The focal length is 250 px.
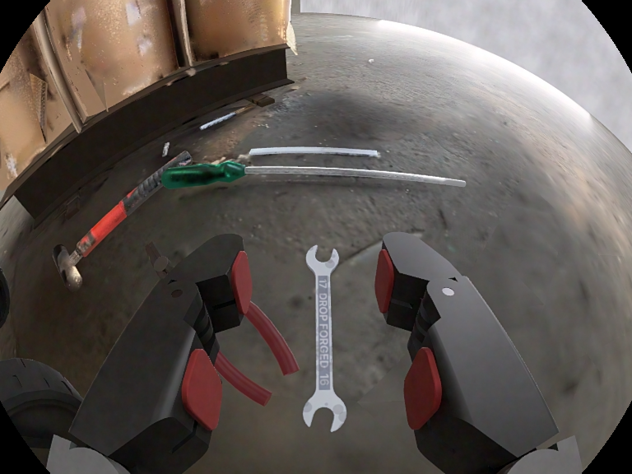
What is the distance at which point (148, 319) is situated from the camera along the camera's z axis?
82 mm

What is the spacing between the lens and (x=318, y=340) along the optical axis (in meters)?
0.201

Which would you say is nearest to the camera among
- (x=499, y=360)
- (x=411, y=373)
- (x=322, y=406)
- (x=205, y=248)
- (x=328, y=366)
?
(x=499, y=360)

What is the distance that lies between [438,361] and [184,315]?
97mm

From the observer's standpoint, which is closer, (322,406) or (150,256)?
(322,406)

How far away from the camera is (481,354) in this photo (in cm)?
6.6

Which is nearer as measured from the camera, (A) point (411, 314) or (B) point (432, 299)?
(B) point (432, 299)

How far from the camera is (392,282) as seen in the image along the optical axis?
0.122 meters

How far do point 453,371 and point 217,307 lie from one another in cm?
11.5

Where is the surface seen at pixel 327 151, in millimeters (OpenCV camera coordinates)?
(18, -131, 362)

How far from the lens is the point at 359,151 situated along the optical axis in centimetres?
36.4

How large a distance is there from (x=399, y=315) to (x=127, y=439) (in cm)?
13.5

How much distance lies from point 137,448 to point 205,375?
0.041 metres

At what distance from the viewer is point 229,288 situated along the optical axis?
12.0 cm

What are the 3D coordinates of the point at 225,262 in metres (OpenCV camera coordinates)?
(-0.049, 0.014, 0.125)

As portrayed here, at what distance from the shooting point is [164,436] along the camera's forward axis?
4.8cm

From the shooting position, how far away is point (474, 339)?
7.3cm
